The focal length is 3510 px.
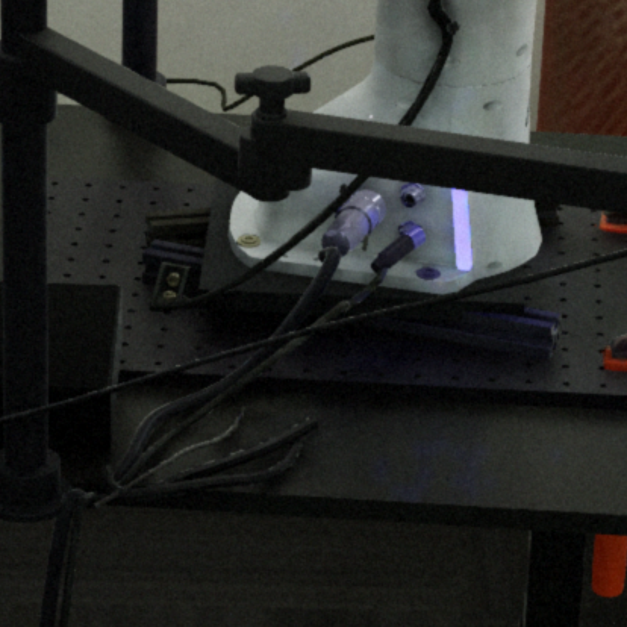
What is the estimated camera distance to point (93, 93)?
2.05 m

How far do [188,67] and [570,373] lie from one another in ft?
4.85

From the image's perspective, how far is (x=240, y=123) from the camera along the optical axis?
109.90 inches

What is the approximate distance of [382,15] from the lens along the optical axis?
242.1 cm

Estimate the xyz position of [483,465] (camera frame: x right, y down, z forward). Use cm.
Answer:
(11.3, 10.1, 231.7)

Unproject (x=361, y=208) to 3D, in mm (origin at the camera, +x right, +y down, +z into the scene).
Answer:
(33, -72, 2409)

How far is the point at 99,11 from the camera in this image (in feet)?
12.44

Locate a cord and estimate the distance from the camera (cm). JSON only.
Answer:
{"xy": [70, 582], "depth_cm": 225.7}

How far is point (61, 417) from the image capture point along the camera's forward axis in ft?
7.54

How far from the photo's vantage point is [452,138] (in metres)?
1.92

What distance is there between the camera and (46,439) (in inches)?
87.90

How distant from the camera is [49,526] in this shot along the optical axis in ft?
12.36
